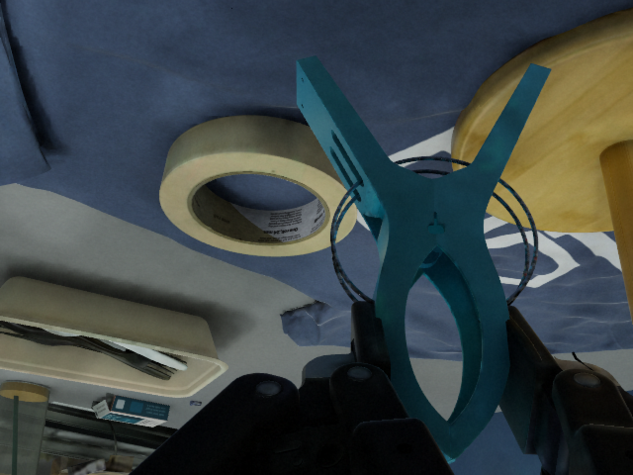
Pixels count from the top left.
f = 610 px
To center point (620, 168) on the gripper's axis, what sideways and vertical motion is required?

Correction is 0.11 m to the right and 0.02 m up.

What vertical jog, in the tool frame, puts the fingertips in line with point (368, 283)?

In the end effector's frame, the vertical correction needed to align with point (368, 283) is 0.10 m down.

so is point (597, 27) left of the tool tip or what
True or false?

False.

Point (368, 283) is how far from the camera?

That's 0.48 m.

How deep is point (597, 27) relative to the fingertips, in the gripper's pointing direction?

0.11 m in the pointing direction.

